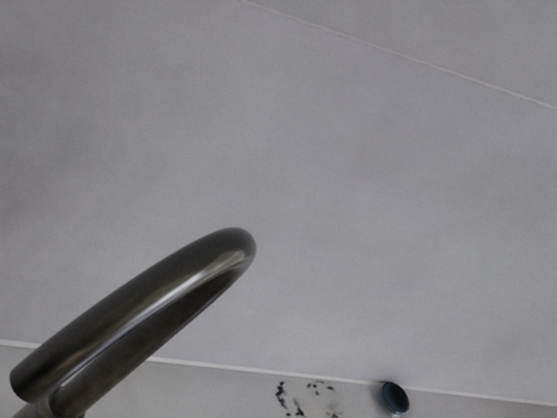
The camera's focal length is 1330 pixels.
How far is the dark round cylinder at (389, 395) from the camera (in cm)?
129.3
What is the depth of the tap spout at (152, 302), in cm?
73.6
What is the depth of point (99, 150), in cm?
89.1
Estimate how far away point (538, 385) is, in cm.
147.5
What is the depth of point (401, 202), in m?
1.054
